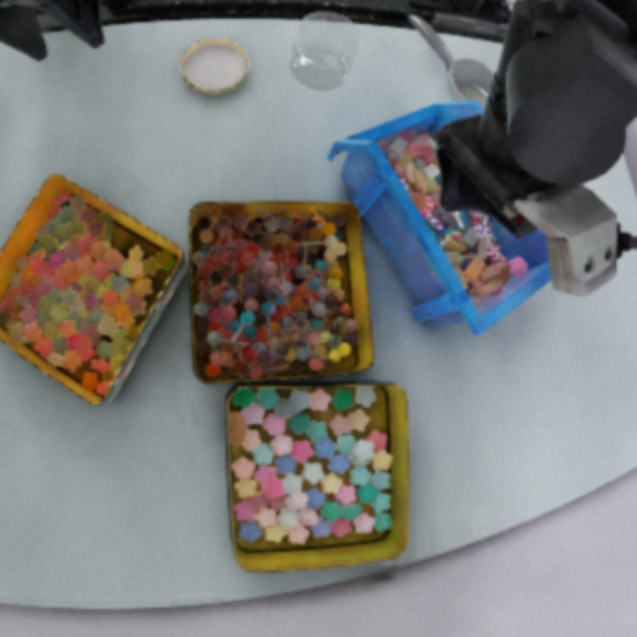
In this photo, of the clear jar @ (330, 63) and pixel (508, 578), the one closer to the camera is pixel (508, 578).
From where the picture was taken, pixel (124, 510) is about 41.3 centimetres away.
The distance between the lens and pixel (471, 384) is 50.4 centimetres.
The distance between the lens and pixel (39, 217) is 41.0 centimetres.
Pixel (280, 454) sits 43.5 centimetres from the camera.
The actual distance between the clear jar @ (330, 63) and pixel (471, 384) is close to 40.3 centimetres.
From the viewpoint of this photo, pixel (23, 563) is 37.8 centimetres away.
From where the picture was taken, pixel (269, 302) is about 45.4 centimetres away.
